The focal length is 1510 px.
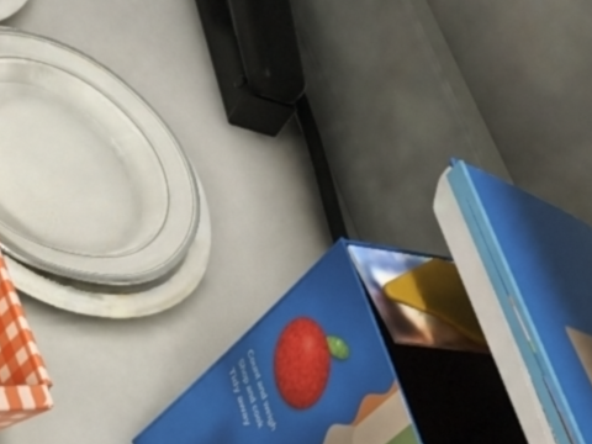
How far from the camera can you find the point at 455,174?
54.7 centimetres

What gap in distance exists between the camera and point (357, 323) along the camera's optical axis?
0.565 m

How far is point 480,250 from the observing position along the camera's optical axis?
53.2 cm

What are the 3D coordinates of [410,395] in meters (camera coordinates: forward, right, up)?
(0.711, 0.053, -0.081)

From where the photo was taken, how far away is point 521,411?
1.665 feet

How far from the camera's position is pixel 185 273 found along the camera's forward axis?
741 millimetres

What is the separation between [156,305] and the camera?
71.4 centimetres

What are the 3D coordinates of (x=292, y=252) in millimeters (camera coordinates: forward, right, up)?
(829, -2, -17)

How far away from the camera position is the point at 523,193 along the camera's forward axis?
0.583 m

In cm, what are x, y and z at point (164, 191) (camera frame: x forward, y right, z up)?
(76.7, -6.7, 1.5)

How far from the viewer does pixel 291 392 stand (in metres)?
0.590

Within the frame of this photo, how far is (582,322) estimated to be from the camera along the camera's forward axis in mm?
551
